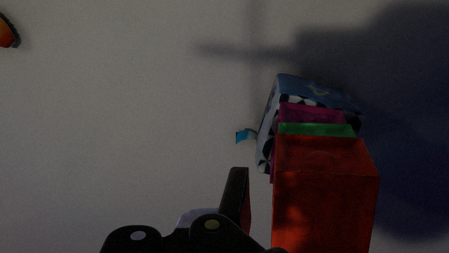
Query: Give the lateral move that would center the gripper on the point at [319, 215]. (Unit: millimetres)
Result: 8 to the left
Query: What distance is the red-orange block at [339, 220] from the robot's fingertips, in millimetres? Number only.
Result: 73
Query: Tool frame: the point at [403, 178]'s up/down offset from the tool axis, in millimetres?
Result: 144 down
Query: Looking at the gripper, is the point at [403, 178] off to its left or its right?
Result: right
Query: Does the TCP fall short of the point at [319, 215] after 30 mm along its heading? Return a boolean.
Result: true
